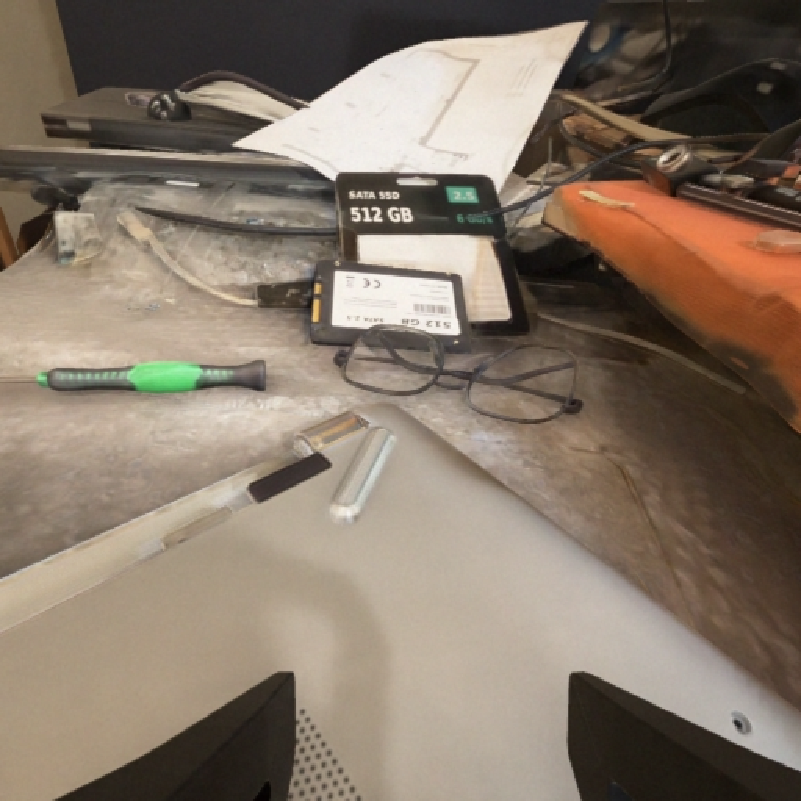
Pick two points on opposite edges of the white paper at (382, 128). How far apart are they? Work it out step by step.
Physical size ≈ 25.9 cm
Endpoints: (242, 147), (542, 107)
Size in pixels = sqrt((542 - 242)^2 + (147 - 107)^2) = 303 px
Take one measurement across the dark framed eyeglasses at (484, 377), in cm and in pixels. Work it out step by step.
Physical size ≈ 13.3 cm
Endpoints: (333, 357), (575, 389)
Size in pixels = sqrt((575 - 333)^2 + (389 - 357)^2) = 244 px
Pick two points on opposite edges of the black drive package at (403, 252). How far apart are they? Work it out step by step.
Physical size ≈ 12.9 cm
Endpoints: (337, 252), (511, 252)
Size in pixels = 511 - 337 = 174 px
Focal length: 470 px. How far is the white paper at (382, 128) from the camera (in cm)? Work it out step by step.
Distance = focal length * physical size / size in pixels = 470 * 25.9 / 303 = 40.2 cm
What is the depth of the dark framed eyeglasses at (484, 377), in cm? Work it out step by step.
Distance = focal length * physical size / size in pixels = 470 * 13.3 / 244 = 25.6 cm
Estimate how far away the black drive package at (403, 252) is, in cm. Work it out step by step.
Distance = focal length * physical size / size in pixels = 470 * 12.9 / 174 = 34.8 cm
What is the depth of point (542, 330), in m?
0.334
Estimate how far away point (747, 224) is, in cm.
23.5
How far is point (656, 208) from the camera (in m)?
0.252
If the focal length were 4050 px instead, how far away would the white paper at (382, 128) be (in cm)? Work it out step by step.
Distance = focal length * physical size / size in pixels = 4050 * 25.9 / 303 = 346.2 cm
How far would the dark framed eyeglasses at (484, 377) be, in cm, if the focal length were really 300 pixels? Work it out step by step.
Distance = focal length * physical size / size in pixels = 300 * 13.3 / 244 = 16.4 cm
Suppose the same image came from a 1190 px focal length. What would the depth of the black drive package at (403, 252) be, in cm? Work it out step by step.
Distance = focal length * physical size / size in pixels = 1190 * 12.9 / 174 = 88.2 cm
